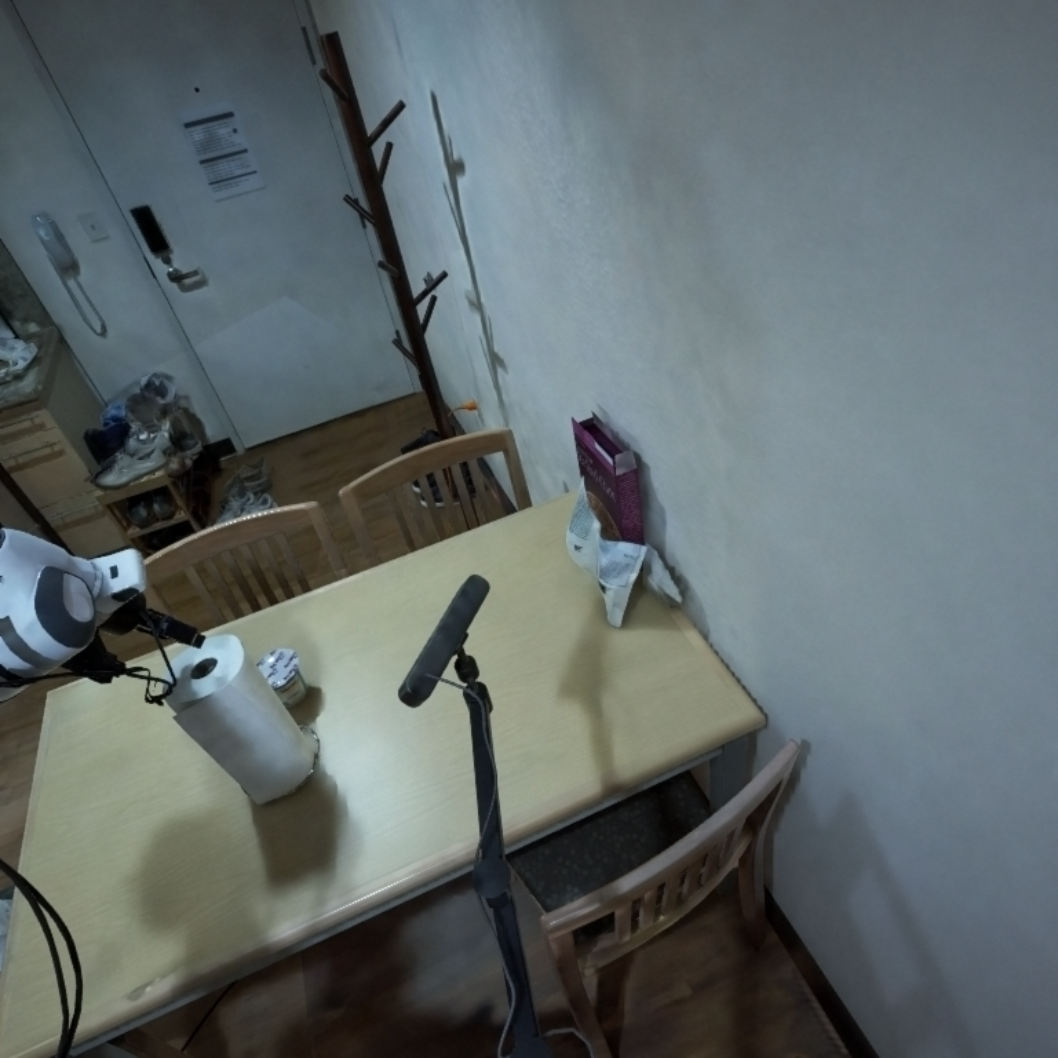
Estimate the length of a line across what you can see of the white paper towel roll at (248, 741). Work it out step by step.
Physical size ≈ 31.6 cm
Opposite edges: (186, 649), (284, 794)
Size in pixels = sqrt((284 - 186)^2 + (794 - 649)^2) = 175 px
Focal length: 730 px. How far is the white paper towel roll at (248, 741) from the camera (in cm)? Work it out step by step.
Distance = focal length * physical size / size in pixels = 730 * 31.6 / 175 = 131.8 cm
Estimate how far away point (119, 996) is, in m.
1.11
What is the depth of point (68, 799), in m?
1.39
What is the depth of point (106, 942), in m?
1.17
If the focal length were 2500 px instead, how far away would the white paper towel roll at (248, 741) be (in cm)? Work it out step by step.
Distance = focal length * physical size / size in pixels = 2500 * 31.6 / 175 = 451.4 cm
